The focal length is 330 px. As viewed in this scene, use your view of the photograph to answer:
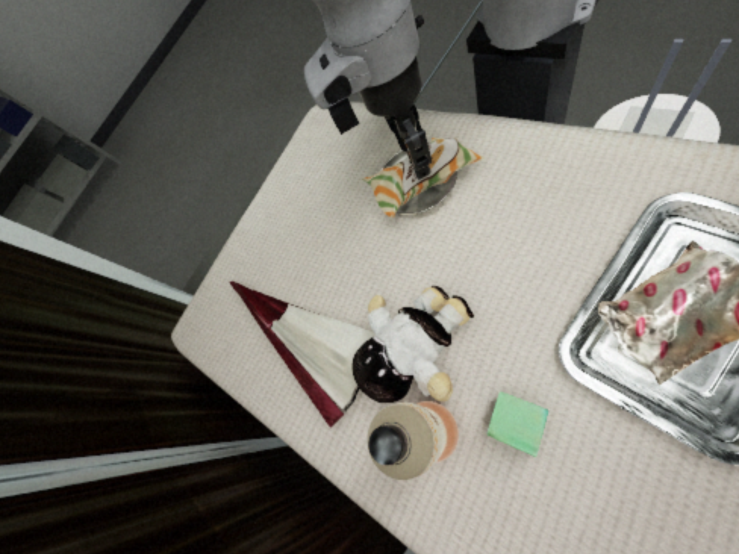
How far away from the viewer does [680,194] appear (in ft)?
1.30

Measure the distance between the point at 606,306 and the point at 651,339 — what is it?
4.9 centimetres

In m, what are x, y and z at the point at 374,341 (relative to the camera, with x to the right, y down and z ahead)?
(0.006, 0.087, 0.431)

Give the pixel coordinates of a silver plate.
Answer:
[427, 202]

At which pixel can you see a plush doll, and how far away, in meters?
(403, 335), 0.405 meters

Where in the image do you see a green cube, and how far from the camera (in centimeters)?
(512,412), 35.1 centimeters

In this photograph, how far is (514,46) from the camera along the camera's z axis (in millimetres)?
561

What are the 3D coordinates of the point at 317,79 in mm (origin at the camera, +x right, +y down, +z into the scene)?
(-58, -215, 359)

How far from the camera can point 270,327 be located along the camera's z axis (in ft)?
1.80

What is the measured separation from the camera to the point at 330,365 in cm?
49.0

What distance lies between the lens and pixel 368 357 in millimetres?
417

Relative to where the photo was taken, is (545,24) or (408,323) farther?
(545,24)

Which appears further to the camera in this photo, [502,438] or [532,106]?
[532,106]

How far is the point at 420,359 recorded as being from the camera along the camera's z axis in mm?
404

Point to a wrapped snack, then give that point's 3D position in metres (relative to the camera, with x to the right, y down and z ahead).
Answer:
(706, 317), at (0.336, 0.041, 0.333)

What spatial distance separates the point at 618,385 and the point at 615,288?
113 mm

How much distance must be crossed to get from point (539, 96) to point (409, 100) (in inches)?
14.75

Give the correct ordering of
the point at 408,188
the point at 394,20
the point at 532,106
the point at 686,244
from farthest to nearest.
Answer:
the point at 532,106 > the point at 408,188 > the point at 686,244 > the point at 394,20

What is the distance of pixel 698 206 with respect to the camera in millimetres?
387

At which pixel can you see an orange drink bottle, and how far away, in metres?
[430, 424], 0.286 metres

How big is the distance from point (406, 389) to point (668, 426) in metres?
0.26

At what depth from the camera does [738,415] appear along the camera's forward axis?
1.068ft
